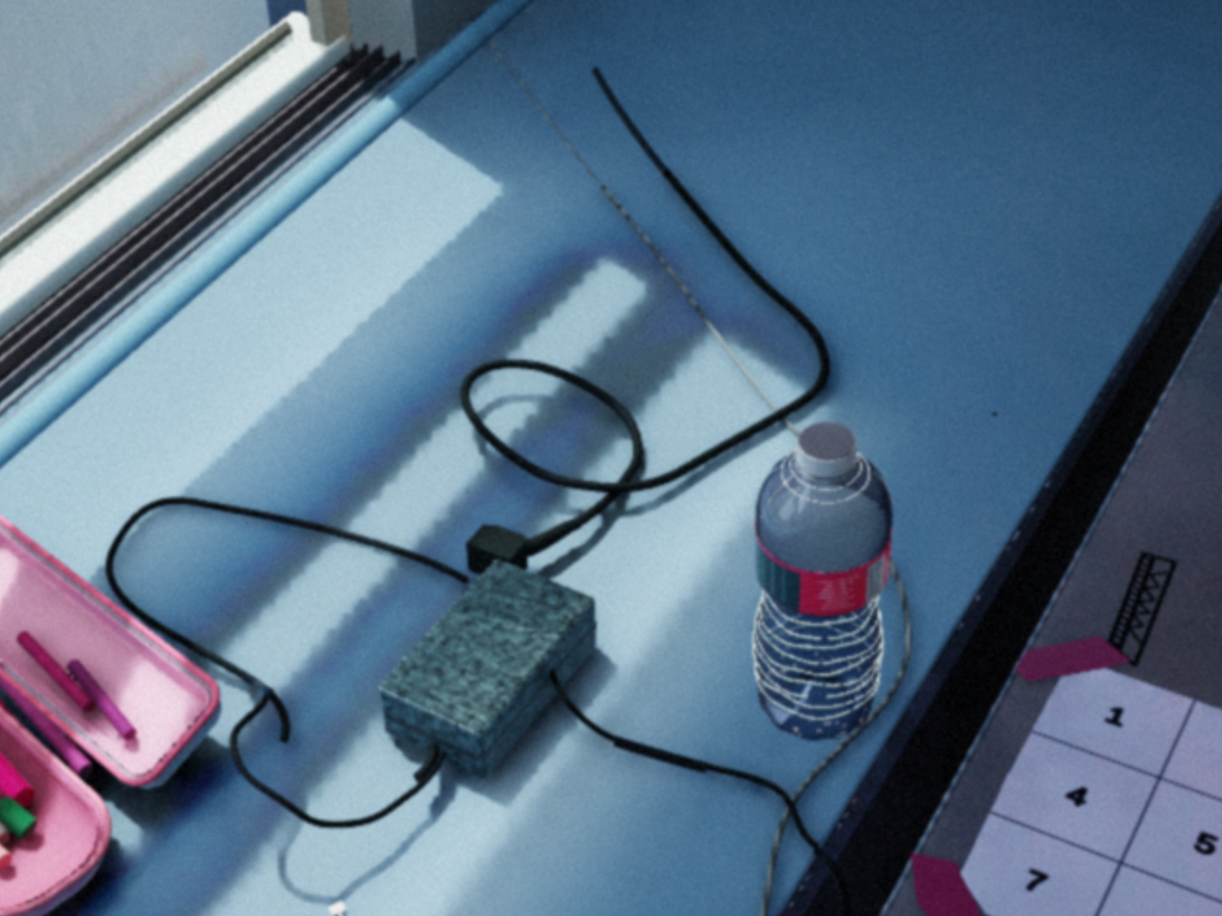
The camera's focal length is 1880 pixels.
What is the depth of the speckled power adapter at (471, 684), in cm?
107.6
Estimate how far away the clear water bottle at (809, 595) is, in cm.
96.4
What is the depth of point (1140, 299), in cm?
125.7
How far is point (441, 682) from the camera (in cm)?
100.8
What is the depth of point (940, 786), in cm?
119.2
